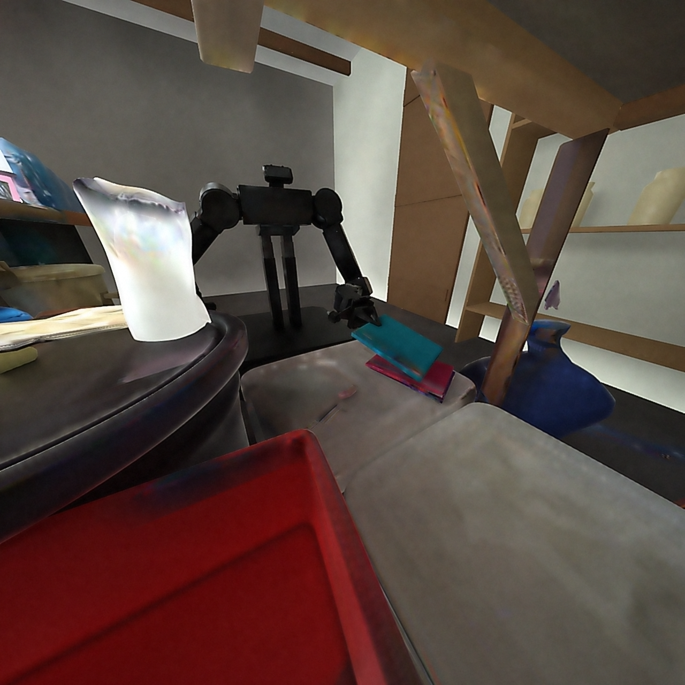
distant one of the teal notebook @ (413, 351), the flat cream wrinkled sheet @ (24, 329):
The teal notebook.
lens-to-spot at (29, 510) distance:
14.6 centimetres.
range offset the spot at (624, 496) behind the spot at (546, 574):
6.8 centimetres.
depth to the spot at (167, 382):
24.9 centimetres.
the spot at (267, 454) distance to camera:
20.9 centimetres.
